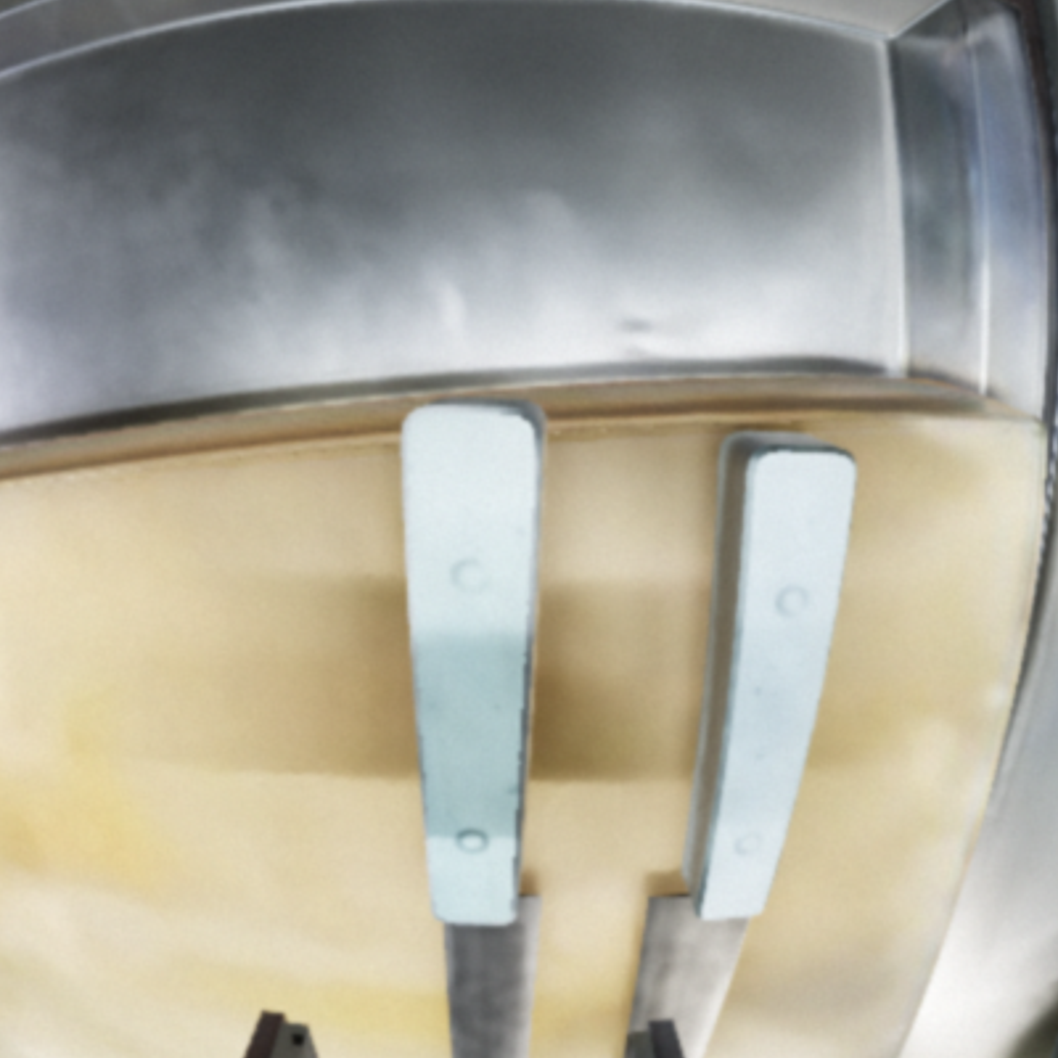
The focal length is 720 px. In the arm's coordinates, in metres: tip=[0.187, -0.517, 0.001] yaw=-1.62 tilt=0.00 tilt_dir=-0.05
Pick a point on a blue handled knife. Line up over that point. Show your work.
Blue handled knife: pixel (741, 810)
Going straight down, the gripper lands at: (479, 792)
Gap right in the picture ≈ 0.063 m
Gap up in the picture ≈ -0.009 m
Picture right, in the arm's axes = (cos(yaw), sin(yaw)) = (cos(-1.62), sin(-1.62)) = (-0.049, -0.999)
Picture up, in the arm's axes = (-sin(yaw), cos(yaw)) = (0.999, -0.049)
Move = gap right × picture right + gap up × picture up = 0.063 × (-0.049, -0.999) + (-0.009) × (0.999, -0.049) = (-0.012, -0.062) m
New position = tip + move = (0.187, -0.517) + (-0.012, -0.062) = (0.175, -0.579) m
Length of the move = √((-0.012)² + (-0.062)²) = 0.063 m
Lined up already (within 0.02 m)? 0.063 ≥ 0.02, so no
